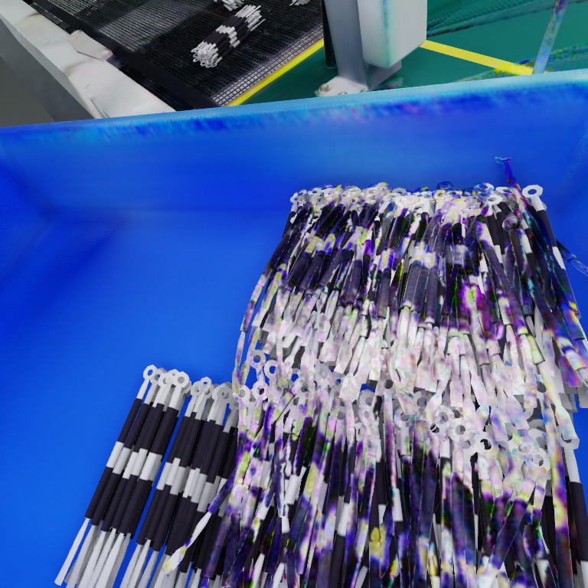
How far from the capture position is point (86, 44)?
0.58 m

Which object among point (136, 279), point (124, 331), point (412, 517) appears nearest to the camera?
point (412, 517)

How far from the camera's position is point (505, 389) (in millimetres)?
146

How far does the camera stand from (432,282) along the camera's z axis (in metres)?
0.17

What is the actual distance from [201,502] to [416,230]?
0.536ft

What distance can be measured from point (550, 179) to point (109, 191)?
0.988 ft

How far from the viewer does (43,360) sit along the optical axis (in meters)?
0.26

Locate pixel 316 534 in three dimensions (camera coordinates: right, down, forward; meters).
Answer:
(0.009, 0.093, 0.153)

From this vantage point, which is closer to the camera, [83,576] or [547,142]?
[83,576]

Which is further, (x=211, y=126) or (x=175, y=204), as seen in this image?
(x=175, y=204)

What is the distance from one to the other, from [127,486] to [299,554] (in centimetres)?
9.2

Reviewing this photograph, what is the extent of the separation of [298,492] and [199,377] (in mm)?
92

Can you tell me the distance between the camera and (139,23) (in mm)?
609

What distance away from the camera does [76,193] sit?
324 mm

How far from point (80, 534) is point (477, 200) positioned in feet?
0.82

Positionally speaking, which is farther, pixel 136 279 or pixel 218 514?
pixel 136 279

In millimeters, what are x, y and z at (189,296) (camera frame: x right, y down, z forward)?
(-69, 2, 261)

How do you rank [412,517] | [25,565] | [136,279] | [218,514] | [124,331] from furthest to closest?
[136,279] > [124,331] > [25,565] > [218,514] > [412,517]

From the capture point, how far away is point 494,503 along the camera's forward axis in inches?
5.43

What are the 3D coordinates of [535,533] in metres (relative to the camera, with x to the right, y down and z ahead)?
(0.080, 0.080, 0.131)

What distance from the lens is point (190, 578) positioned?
174mm

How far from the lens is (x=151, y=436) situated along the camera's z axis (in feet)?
0.66

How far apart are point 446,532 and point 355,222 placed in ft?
0.46
